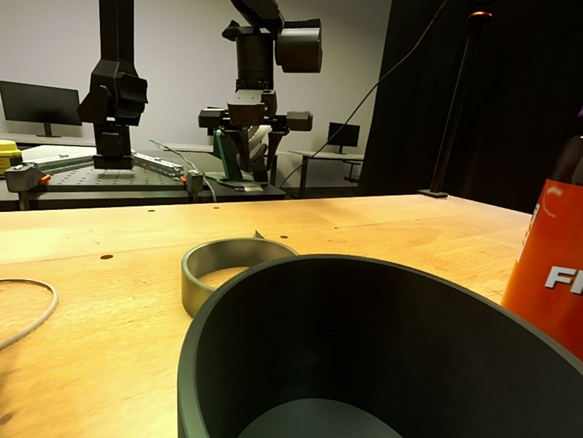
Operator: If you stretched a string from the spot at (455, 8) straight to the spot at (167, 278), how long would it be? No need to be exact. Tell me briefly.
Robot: About 84 centimetres.
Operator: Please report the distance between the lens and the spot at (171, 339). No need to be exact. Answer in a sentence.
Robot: Its depth is about 14 centimetres.
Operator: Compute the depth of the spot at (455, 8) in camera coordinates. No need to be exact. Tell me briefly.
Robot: Looks like 65 centimetres.
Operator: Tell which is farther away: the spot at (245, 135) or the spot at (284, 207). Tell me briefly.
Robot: Looks like the spot at (245, 135).
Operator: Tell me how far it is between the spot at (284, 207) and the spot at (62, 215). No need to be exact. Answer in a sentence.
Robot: They're about 27 centimetres apart.
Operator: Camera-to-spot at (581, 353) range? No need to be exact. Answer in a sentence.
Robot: It's about 10 centimetres away.
